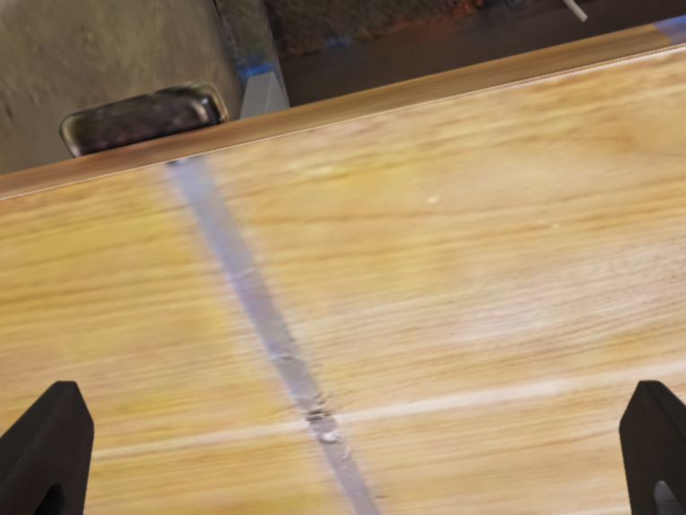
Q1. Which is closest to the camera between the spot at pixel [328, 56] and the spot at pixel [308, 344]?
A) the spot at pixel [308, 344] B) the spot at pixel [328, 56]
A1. A) the spot at pixel [308, 344]

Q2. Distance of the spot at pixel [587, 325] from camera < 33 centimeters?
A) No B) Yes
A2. A) No

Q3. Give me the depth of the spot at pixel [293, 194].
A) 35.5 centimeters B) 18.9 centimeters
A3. A) 35.5 centimeters

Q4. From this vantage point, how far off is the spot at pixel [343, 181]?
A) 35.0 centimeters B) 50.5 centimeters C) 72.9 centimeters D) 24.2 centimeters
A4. A) 35.0 centimeters

